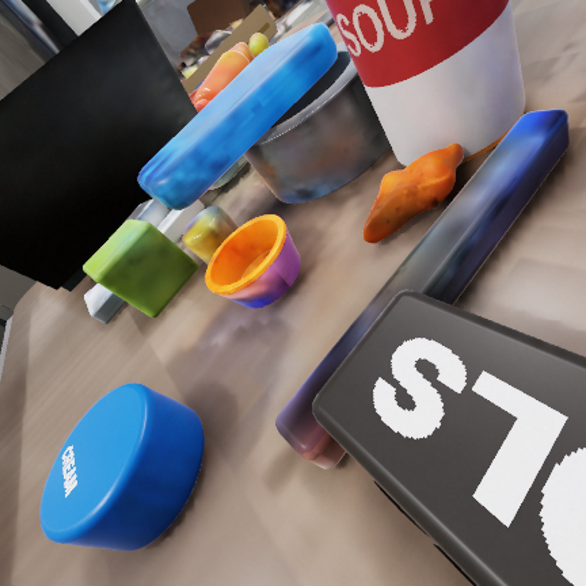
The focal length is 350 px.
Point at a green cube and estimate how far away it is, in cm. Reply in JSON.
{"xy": [149, 271], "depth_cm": 24.2}
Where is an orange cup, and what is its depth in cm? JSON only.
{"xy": [255, 236], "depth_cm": 20.9}
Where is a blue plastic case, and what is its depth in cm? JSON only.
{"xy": [240, 121], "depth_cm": 19.5}
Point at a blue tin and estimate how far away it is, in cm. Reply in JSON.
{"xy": [152, 463], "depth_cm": 12.8}
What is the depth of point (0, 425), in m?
0.297
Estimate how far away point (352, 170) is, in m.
0.211
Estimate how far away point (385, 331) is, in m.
0.087
